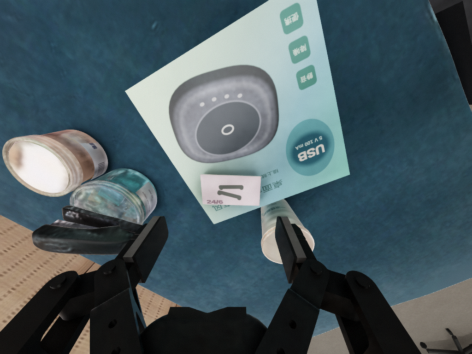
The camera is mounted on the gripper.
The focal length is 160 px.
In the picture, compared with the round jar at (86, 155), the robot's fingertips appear lower.
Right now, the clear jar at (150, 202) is 0.188 meters from the gripper tips.
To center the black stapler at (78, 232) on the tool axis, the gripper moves 0.187 meters left and 0.060 meters down.
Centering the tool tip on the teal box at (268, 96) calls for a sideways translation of 0.039 meters right.
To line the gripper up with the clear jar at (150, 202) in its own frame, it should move 0.131 meters left and 0.063 meters down.
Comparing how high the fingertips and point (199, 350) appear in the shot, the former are higher.
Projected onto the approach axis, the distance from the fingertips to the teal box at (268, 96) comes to 0.050 meters.
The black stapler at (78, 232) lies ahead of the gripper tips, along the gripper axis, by 0.049 meters.
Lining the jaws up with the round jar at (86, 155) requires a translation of 0.205 meters left and 0.018 meters up.
